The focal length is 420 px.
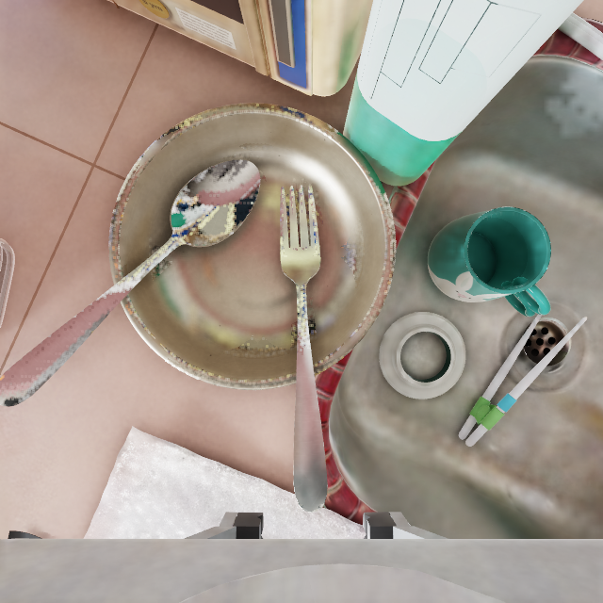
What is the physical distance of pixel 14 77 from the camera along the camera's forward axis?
0.27 metres

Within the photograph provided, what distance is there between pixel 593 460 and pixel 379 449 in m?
0.23

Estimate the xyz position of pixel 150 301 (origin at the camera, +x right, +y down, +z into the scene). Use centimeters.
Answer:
(-9.1, 0.0, 25.3)

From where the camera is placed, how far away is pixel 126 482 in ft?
0.85

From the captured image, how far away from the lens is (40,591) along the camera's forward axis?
0.09 meters

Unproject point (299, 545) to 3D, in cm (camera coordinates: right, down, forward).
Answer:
(-0.1, 6.5, 11.2)

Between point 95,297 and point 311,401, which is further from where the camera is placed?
point 95,297

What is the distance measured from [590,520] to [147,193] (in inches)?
19.54

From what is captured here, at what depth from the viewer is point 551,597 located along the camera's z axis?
89 mm

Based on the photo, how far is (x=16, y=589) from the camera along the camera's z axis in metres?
0.09

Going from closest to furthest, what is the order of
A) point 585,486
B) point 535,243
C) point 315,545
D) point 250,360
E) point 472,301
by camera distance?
point 315,545 → point 250,360 → point 535,243 → point 472,301 → point 585,486

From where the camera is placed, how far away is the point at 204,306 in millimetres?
271

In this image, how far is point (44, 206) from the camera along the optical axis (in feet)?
0.89

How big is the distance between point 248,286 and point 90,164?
0.423ft

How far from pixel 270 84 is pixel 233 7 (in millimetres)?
81

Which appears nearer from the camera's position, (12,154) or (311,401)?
(311,401)

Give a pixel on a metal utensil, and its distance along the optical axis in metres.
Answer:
(311, 449), 0.225 metres

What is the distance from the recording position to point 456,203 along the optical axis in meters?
0.42

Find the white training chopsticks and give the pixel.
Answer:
[491, 413]
